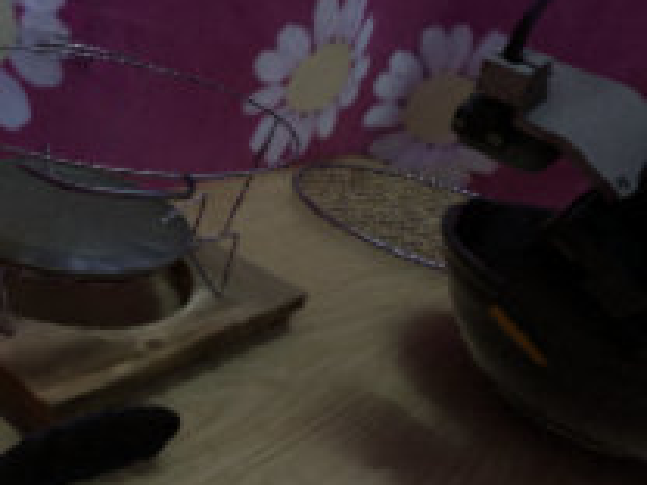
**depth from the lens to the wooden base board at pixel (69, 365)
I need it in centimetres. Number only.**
33.6

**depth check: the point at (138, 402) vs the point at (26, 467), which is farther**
point at (138, 402)

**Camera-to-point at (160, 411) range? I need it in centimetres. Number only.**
31.4

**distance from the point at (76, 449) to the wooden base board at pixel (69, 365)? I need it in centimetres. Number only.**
5.2

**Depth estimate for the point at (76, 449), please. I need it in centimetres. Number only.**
29.7

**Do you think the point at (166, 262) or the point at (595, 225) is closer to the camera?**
point at (595, 225)

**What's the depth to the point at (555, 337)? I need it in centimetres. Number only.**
37.6

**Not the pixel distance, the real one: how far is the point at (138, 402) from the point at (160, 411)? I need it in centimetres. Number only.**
6.1

